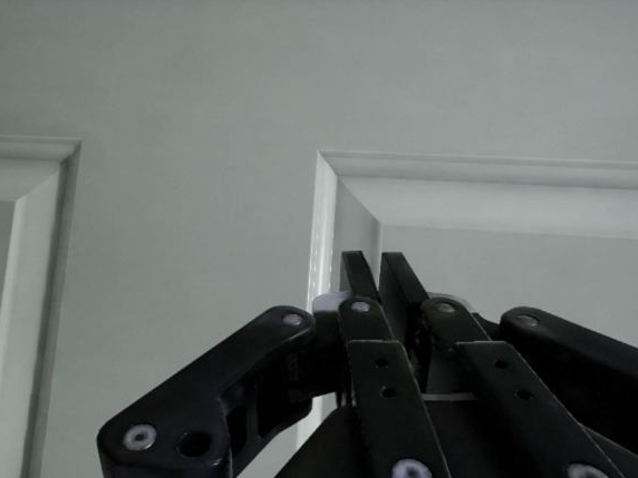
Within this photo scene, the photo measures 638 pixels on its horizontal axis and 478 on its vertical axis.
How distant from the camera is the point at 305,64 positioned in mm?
350

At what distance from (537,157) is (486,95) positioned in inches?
2.14

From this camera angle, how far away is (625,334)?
328 mm

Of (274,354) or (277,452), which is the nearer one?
(274,354)

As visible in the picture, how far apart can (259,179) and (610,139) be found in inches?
9.30

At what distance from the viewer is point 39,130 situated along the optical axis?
1.135 feet

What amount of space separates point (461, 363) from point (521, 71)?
304 millimetres

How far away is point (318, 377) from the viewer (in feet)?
0.401

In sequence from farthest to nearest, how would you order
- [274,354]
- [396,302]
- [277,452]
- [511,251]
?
1. [511,251]
2. [277,452]
3. [396,302]
4. [274,354]

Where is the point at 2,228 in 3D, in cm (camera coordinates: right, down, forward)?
(-24.0, -0.7, 34.0)

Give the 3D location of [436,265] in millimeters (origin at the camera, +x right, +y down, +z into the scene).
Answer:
(78, 19, 335)

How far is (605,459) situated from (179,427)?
0.221 feet

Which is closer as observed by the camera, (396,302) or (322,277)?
(396,302)

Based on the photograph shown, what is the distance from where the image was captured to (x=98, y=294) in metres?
0.329

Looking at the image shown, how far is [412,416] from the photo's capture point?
81mm

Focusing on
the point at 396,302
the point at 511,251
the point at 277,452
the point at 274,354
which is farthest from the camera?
the point at 511,251

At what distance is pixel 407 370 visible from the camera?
9.3 centimetres

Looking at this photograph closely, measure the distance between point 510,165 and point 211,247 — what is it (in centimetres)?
21.3

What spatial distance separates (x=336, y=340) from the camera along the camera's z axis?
0.119 m

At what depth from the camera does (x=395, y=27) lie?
35.3 centimetres

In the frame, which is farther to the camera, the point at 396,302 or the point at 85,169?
the point at 85,169

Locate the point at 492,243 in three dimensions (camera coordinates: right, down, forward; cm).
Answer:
(11.5, 0.3, 33.7)

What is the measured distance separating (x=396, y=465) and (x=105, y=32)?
1.264 ft
